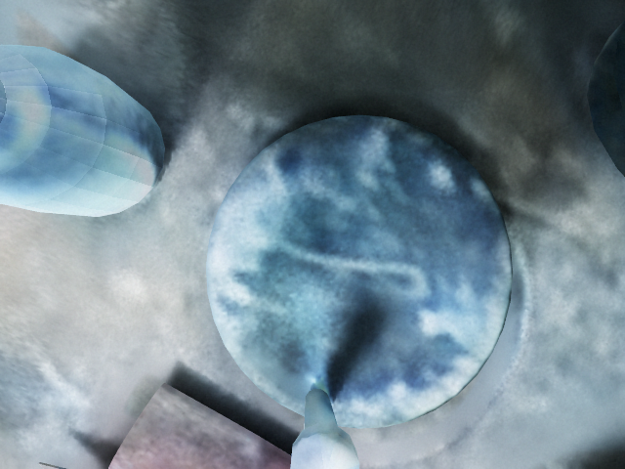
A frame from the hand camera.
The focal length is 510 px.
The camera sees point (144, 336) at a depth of 18.1 cm.
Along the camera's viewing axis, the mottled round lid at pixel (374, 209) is 16.4 cm out.
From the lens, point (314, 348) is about 16.2 cm away.
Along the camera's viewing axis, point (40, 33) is 18.6 cm out.
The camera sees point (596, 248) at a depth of 17.9 cm.
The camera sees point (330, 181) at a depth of 16.5 cm.
